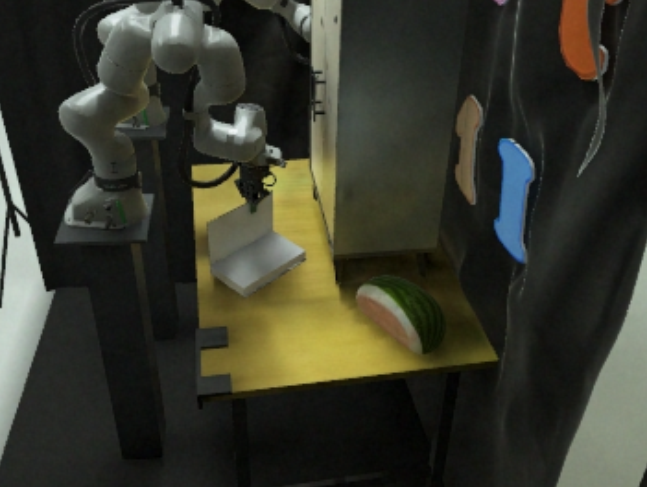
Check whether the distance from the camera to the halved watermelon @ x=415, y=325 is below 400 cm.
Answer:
yep
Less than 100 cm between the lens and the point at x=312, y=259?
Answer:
nope
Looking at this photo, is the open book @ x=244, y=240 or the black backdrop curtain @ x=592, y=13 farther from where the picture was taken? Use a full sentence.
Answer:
Between the black backdrop curtain @ x=592, y=13 and the open book @ x=244, y=240, the one that lies farther from the camera is the open book.
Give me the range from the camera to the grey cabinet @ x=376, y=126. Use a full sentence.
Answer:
The grey cabinet @ x=376, y=126 is at a depth of 200 cm.
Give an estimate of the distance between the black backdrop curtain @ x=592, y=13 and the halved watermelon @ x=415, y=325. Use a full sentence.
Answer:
From the black backdrop curtain @ x=592, y=13 to the halved watermelon @ x=415, y=325 it is 116 cm.
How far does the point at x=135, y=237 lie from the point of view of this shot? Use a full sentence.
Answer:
The estimated depth of the point at x=135, y=237 from the camera is 211 cm.
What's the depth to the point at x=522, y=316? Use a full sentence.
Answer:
The camera depth at the point at x=522, y=316 is 179 cm.
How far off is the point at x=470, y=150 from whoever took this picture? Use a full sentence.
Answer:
Seen from the camera, the point at x=470, y=150 lies at a depth of 198 cm.
